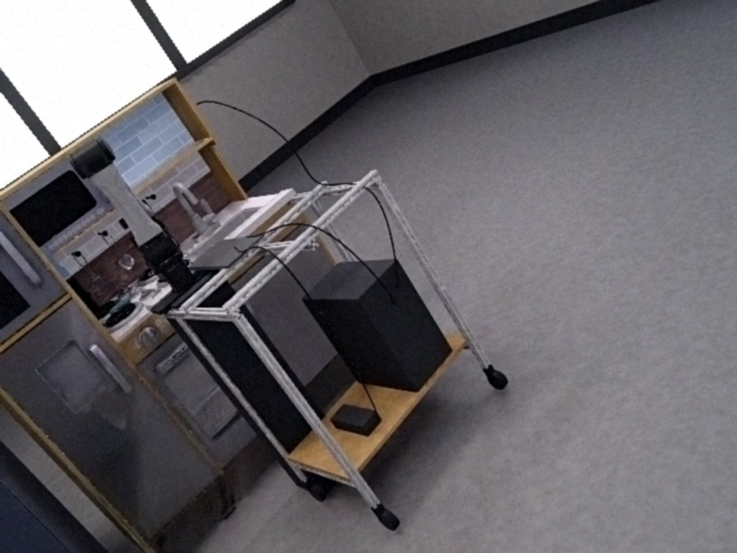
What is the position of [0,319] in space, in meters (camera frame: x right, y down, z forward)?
(-0.903, 0.106, 1.893)

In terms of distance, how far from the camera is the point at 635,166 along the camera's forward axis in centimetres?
271.4

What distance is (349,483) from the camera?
1.81m

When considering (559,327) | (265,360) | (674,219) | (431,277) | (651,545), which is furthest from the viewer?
(674,219)

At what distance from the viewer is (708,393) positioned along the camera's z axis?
5.458ft

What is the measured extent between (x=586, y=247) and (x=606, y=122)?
3.130 feet

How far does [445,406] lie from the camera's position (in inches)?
83.86

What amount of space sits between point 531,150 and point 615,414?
5.941ft

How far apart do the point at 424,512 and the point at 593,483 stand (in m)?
0.41

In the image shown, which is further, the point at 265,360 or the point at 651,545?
the point at 265,360

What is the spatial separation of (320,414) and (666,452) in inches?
34.54

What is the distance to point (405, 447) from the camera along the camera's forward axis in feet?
6.79

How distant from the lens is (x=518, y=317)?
2305 millimetres

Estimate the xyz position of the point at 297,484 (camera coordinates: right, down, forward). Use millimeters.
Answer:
(-199, 584, 2167)

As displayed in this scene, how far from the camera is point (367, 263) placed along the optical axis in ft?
6.43

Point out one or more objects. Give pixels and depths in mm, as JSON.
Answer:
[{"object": "grey fridge door", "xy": [146, 479], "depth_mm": 2113}]

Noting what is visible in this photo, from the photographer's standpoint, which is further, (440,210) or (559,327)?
(440,210)

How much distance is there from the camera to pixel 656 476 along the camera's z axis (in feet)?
5.10
